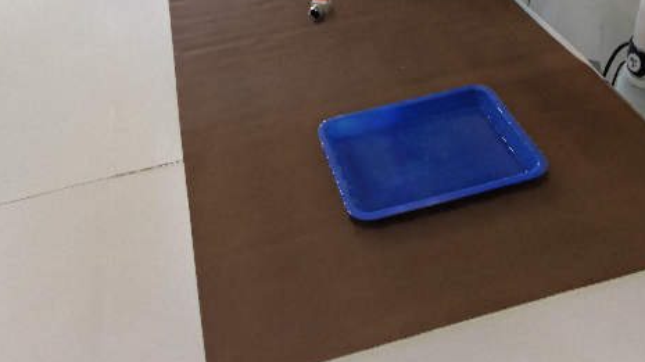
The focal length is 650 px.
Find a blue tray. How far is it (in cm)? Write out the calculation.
Location: (455, 146)
Edges: (333, 174), (521, 126)
Size in the image = √((521 - 333)² + (174 - 126)²) = 194 px
Physical size ≈ 33.4 cm
Distance = focal length · physical size / size in the image = 650 · 33.4 / 194 = 111.9 cm
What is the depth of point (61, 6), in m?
1.718
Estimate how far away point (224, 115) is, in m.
1.264
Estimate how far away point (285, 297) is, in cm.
93.1
